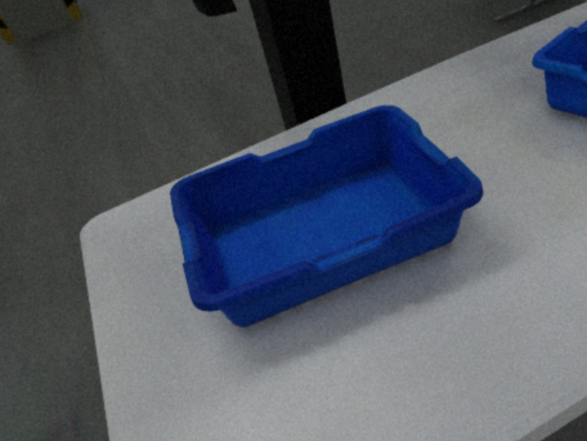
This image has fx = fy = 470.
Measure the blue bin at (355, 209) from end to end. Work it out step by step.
Real size ≈ 32.0 cm
Edge pixels: (182, 264), (458, 158)
Size in the image = √((458 − 182)² + (264 − 158)²) = 296 px
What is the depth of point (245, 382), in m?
0.469
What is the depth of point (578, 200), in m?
0.554
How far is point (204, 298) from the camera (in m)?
0.448
